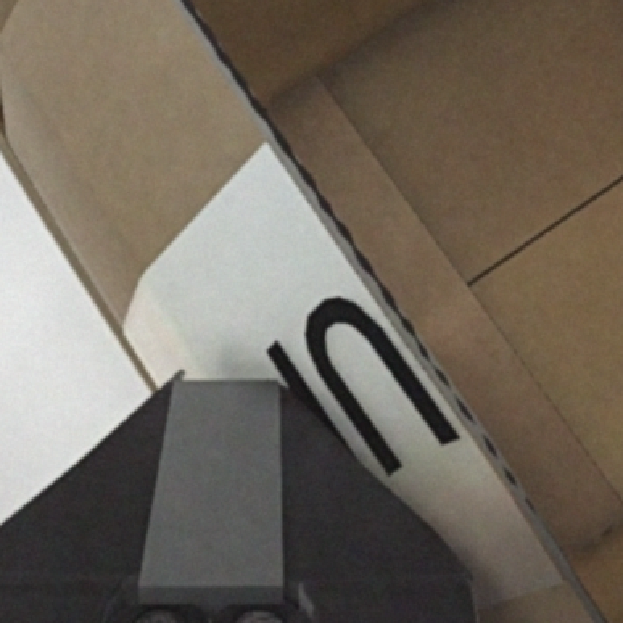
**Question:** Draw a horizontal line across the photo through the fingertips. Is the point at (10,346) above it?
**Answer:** Yes.

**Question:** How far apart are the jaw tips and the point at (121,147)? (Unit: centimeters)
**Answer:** About 4.2 cm straight-line.

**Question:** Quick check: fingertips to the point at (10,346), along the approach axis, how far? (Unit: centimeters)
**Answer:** Around 13.5 cm forward.

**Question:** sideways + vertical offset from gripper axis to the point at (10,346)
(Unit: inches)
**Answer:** You'd move 2.4 in left and 1.9 in down.

